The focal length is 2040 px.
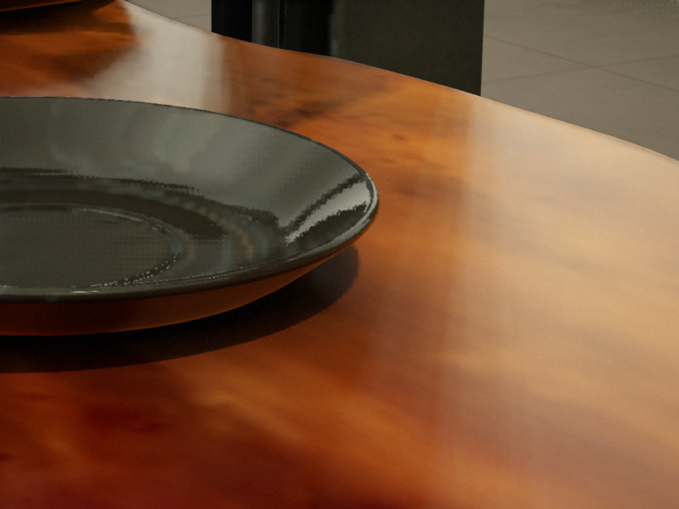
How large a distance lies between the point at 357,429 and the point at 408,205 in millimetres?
152

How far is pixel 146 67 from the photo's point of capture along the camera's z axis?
0.680 metres

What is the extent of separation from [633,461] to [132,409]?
3.78 inches

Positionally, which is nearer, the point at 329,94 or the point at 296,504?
the point at 296,504

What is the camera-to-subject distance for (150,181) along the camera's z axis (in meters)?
0.520

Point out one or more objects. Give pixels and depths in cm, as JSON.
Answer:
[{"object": "black saucer", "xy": [254, 213], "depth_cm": 49.8}]

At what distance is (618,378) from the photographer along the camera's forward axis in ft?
1.358

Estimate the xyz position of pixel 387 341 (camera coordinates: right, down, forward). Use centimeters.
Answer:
(1.0, 1.8, 43.2)

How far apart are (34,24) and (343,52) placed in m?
0.299

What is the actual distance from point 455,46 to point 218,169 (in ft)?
1.841

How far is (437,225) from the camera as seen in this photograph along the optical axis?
1.685 ft

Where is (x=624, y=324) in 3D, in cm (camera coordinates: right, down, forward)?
(6.2, 1.5, 44.5)

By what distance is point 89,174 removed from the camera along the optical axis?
1.716 feet

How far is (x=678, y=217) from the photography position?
52.5cm

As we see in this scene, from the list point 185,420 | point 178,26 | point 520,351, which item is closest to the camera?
point 185,420

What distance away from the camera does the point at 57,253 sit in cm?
47.0

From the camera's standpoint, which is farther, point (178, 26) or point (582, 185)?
point (178, 26)

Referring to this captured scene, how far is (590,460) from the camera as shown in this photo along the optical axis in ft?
1.226
